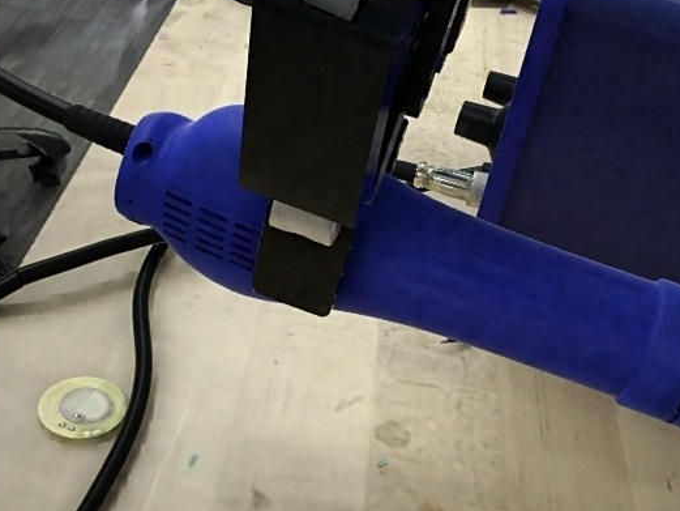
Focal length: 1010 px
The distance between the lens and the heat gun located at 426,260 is 0.260 m.
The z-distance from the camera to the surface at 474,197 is 0.425 m.
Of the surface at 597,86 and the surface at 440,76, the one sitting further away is the surface at 440,76.
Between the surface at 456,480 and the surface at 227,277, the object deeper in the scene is the surface at 456,480.
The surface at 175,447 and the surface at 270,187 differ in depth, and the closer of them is the surface at 270,187.
